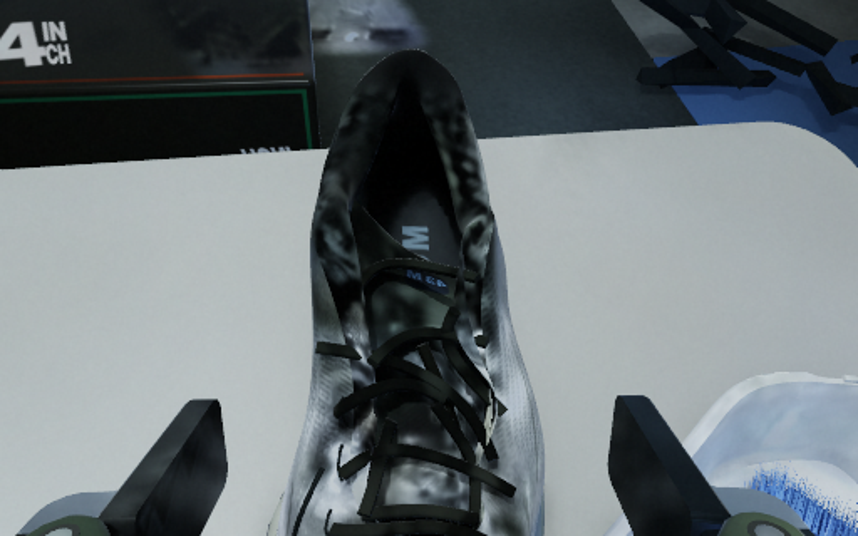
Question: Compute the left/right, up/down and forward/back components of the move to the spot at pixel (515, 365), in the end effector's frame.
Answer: The fingertips will meet the spot at pixel (515, 365) after a gripper-frame move of 34 millimeters to the right, 26 millimeters down and 68 millimeters forward.

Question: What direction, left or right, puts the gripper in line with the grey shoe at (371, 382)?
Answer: To reach the grey shoe at (371, 382), the hand has to go left.

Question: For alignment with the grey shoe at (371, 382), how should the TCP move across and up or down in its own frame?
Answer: The in-plane displacement from the gripper axis to the grey shoe at (371, 382) amounts to 16 millimeters to the left and 16 millimeters down.

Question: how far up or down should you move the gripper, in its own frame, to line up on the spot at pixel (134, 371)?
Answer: For the arm to point straight at the spot at pixel (134, 371), its up/down shift in the gripper's own frame is 55 millimeters down.

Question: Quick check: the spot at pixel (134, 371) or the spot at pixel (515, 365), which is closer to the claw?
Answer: Between the spot at pixel (134, 371) and the spot at pixel (515, 365), the end effector is closest to the spot at pixel (515, 365).

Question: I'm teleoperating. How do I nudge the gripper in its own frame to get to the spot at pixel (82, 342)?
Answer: The TCP reaches the spot at pixel (82, 342) after a tool-frame translation of 164 millimeters to the left, 45 millimeters down and 129 millimeters forward.

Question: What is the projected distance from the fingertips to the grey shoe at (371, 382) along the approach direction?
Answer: Depth-wise, along the approach, the grey shoe at (371, 382) lies in front of the fingers by 39 millimeters.

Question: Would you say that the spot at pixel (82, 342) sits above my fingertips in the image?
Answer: Yes.

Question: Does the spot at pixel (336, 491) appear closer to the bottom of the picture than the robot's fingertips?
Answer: Yes.

